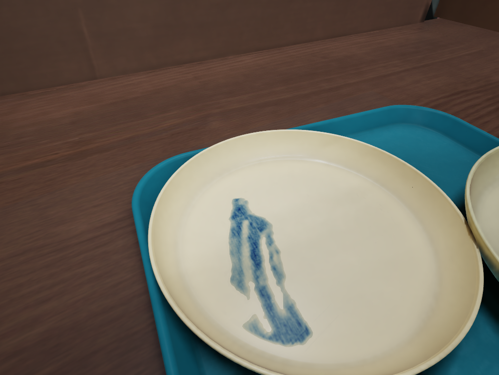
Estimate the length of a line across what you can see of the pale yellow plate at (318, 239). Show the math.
True size ≈ 17.9 cm
Edges: (149, 252), (479, 252)
Size in the image = 479 - 149 = 330 px
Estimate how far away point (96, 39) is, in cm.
36.0
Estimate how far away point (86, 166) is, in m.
0.252
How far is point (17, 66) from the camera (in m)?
0.338
